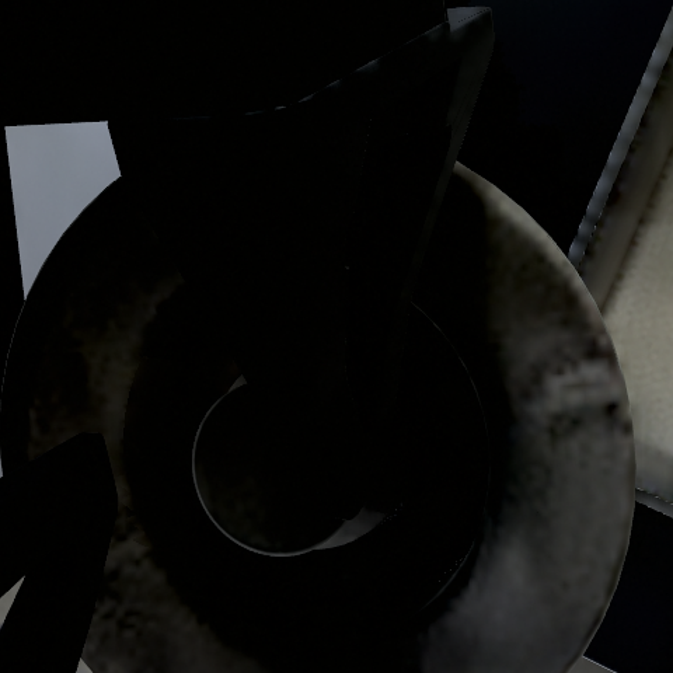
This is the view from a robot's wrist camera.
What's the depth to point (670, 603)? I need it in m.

0.247

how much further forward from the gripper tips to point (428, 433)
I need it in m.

0.043

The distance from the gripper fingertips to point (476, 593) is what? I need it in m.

0.041

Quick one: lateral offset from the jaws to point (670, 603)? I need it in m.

right by 0.075

